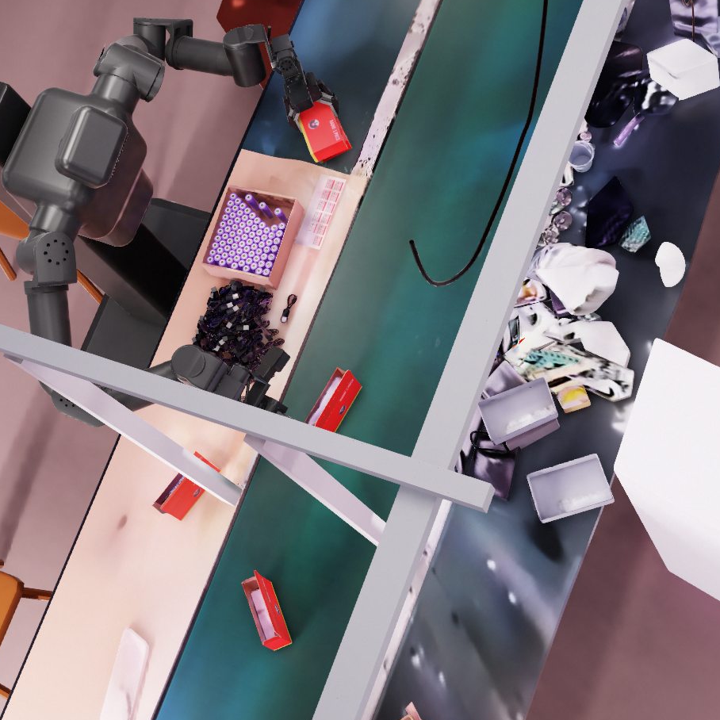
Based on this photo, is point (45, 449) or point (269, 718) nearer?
point (269, 718)

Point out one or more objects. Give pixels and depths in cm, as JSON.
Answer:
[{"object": "red box", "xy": [331, 412], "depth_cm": 356.2}, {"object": "white bag", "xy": [565, 274], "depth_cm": 349.3}, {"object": "grey rectangular container", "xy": [556, 500], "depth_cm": 341.7}, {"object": "white sticker sheet", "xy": [330, 187], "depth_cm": 382.2}, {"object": "grey tray", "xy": [521, 408], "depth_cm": 346.9}]

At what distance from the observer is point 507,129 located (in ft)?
12.335

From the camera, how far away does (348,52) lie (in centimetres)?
392.9

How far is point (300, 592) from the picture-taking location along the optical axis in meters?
3.537

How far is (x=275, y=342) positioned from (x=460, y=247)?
1.579 feet

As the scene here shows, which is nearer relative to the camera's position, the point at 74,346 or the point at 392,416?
the point at 392,416

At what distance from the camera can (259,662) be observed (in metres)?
3.511

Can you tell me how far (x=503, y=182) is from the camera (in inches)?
146.46

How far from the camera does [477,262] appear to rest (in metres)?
3.674

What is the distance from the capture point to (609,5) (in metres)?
2.576

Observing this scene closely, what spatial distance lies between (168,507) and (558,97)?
1.464 m

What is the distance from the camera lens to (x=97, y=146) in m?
3.242

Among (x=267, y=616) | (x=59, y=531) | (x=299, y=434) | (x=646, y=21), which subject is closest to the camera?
(x=299, y=434)

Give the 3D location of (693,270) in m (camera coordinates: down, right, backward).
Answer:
(-0.243, 0.899, -4.313)

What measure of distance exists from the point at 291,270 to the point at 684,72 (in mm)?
1009

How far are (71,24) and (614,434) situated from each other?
2505 mm

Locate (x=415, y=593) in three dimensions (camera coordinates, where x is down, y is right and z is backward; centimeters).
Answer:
(50.6, 12.1, -346.5)
